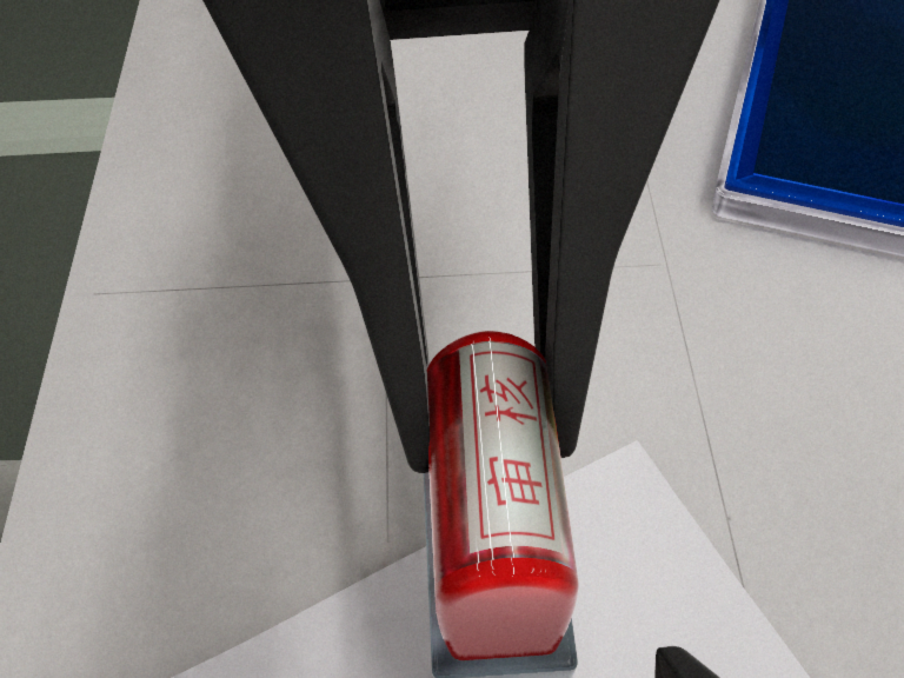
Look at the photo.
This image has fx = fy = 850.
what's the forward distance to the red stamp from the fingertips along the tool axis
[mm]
approximately 11 mm
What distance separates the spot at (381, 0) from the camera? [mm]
approximately 136 mm
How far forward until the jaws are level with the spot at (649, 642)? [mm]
approximately 86 mm
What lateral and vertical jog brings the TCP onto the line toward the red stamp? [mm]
right 0 mm, up 17 mm
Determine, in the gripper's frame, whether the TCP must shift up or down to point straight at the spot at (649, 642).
down
